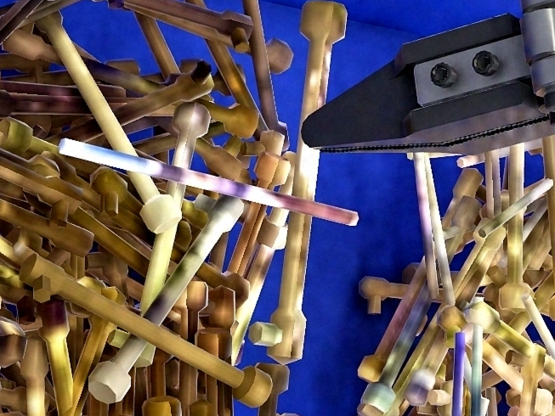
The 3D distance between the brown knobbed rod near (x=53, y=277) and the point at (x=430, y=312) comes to 25.2 centimeters.
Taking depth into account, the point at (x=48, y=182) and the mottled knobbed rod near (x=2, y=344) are 6.6 centimeters apart.
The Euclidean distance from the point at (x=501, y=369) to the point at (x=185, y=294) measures 14.5 centimeters.
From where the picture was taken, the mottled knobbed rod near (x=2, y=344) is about 48.3 centimeters away.
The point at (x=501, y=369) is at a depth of 66.7 centimeters.
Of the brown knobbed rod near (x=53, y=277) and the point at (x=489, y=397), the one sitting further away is the point at (x=489, y=397).
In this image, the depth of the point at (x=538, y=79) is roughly 39.1 centimeters.
